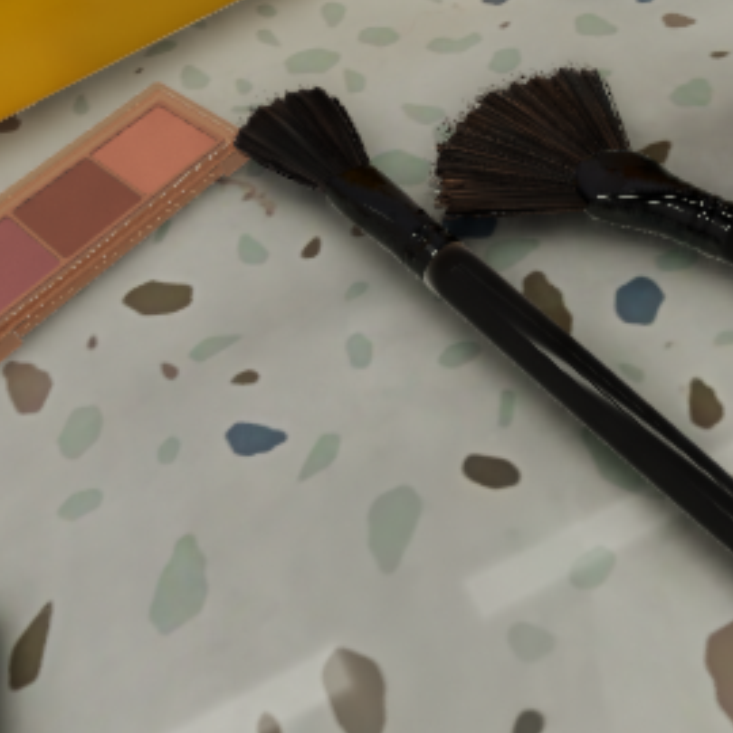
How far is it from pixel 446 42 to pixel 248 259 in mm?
113

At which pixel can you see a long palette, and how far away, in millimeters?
(69,240), 210 millimeters

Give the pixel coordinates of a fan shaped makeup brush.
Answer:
(568, 147)

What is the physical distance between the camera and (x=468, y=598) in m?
0.16

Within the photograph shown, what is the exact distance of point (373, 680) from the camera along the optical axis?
0.15m

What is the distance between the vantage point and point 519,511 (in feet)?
0.55

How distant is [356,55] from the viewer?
10.05 inches

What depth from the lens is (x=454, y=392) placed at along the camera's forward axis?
0.18m

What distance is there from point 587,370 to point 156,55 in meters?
0.20

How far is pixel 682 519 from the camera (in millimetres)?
163

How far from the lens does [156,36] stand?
0.27m

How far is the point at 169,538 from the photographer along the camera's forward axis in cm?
17.4

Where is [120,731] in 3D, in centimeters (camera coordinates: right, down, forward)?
(-5.0, 7.3, 15.5)

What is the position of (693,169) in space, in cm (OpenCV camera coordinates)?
(9.5, -5.9, 21.1)
